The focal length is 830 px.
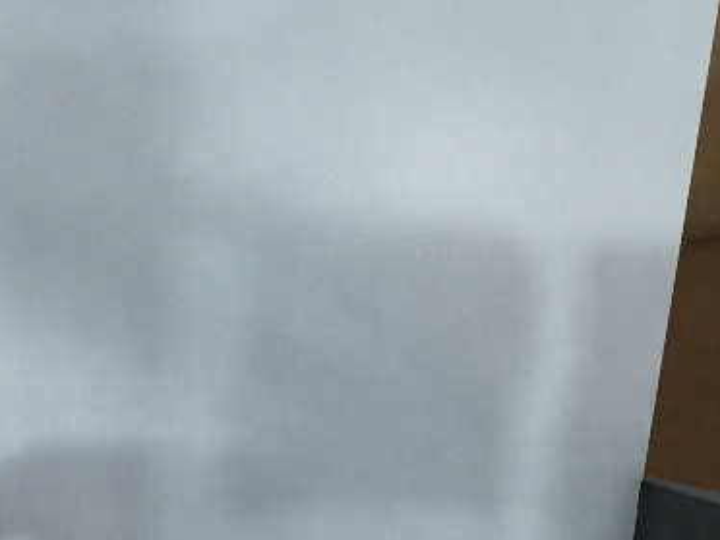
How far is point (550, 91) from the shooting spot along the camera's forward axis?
10.4cm

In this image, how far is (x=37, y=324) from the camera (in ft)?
0.340

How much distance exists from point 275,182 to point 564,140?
0.036m

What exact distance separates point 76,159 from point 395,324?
45 millimetres

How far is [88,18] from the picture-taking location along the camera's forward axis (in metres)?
0.095

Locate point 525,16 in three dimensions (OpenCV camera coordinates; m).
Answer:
(0.019, -0.030, 0.101)

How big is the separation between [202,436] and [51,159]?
0.135 ft

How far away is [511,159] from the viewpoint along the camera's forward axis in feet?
0.346

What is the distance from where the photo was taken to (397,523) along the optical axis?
0.384ft

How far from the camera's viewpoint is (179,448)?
4.34 inches

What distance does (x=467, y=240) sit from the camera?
10.7 centimetres

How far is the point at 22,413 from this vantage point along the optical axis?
0.349ft

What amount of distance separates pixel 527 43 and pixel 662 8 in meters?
0.016

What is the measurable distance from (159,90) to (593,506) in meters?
0.081

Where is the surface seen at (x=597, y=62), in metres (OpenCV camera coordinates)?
(0.028, -0.025, 0.104)

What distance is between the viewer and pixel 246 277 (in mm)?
105

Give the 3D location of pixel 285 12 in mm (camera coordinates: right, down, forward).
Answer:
(-9, -30, 98)
